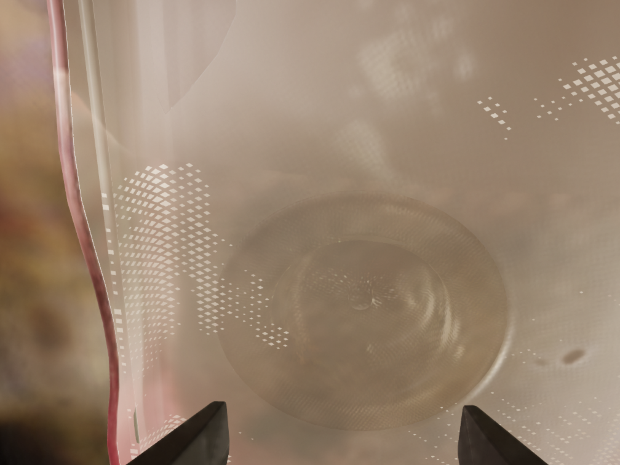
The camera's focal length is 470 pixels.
So is the point at (25, 232) left of the fingers, or right of them? Answer in JSON. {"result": "left"}
Up or down, in the image from the gripper's camera, to point the fingers at the point at (25, 232)? Answer in JSON. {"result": "up"}
If the end effector travels 5.3 inches straight along where it's pointed, does it stop short of the point at (25, 232)? Answer in JSON. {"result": false}
